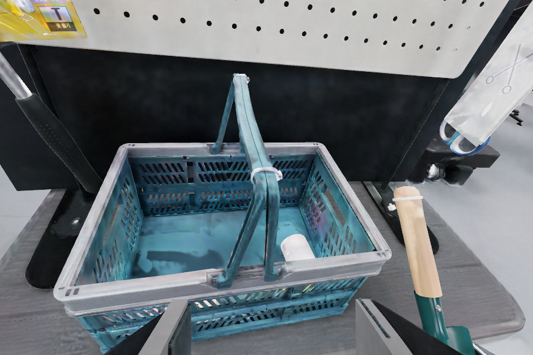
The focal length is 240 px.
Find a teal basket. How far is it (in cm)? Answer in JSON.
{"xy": [193, 242], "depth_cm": 38.7}
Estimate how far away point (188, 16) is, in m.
0.271
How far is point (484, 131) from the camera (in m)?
0.312
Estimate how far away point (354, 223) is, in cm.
29.2
